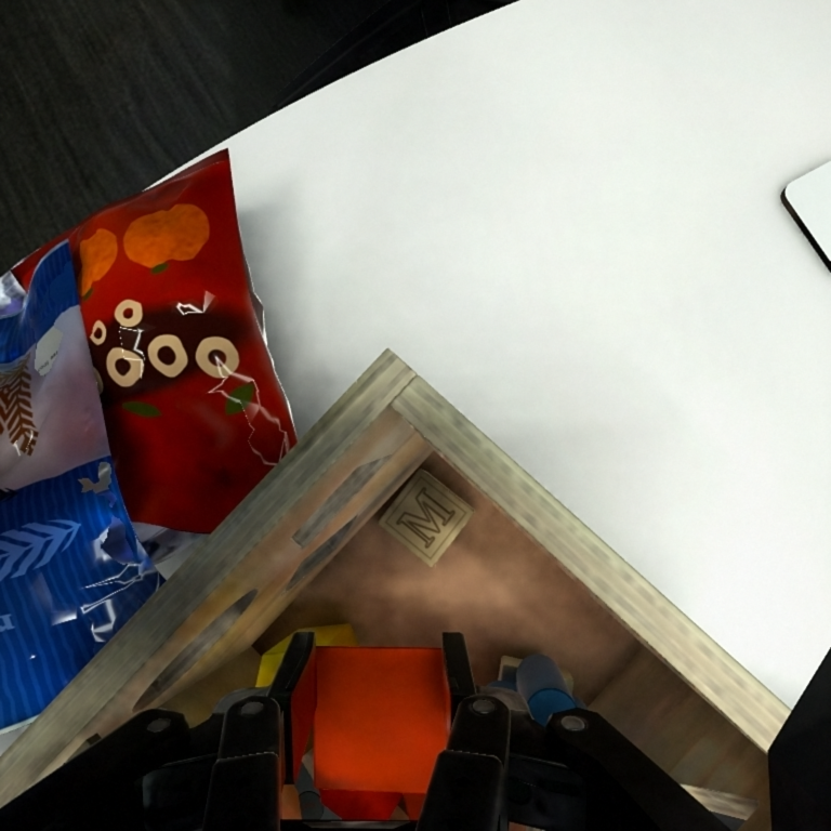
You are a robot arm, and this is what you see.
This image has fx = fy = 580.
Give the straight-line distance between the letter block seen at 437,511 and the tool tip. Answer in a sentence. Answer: Distance is 2.8 inches.
